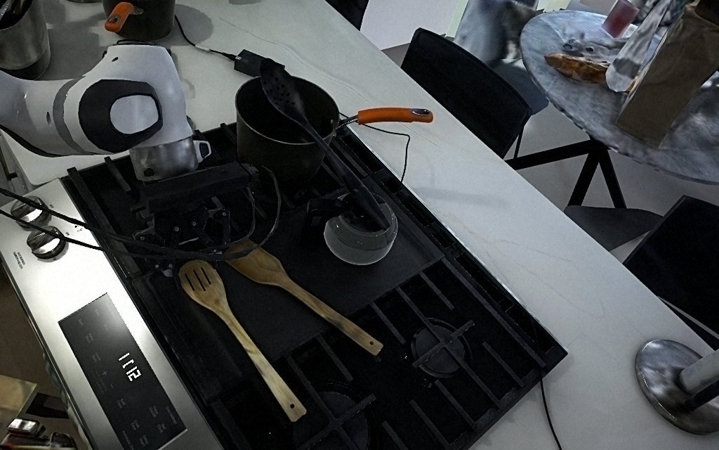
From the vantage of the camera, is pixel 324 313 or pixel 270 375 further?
pixel 324 313

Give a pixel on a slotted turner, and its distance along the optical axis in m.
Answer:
(274,381), 0.722 m

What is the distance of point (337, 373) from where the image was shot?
84.0 cm

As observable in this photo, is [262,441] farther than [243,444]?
Yes

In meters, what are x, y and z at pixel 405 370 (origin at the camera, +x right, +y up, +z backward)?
(0.077, -0.244, -0.871)

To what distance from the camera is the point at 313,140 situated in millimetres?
1070

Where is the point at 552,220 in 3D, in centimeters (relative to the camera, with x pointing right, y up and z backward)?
(43.5, 1.0, -116.9)

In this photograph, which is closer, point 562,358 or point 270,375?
point 270,375

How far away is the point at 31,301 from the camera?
79.5 centimetres

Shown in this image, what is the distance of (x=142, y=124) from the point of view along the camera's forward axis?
0.642m

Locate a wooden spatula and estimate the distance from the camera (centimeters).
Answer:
[260,272], 86.2 centimeters

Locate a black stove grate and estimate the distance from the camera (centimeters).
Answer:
(427, 280), 93.6 centimeters

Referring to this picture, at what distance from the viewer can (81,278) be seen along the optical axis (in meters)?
0.817

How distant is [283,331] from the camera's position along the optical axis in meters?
0.814

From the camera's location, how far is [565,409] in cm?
87.4

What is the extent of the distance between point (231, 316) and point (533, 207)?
0.739 m

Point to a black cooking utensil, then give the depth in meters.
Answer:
[359, 193], 0.866 meters

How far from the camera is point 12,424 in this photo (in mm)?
785

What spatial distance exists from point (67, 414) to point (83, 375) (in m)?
0.228

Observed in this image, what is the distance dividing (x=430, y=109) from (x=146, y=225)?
0.752 meters

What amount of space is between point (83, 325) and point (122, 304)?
61 mm
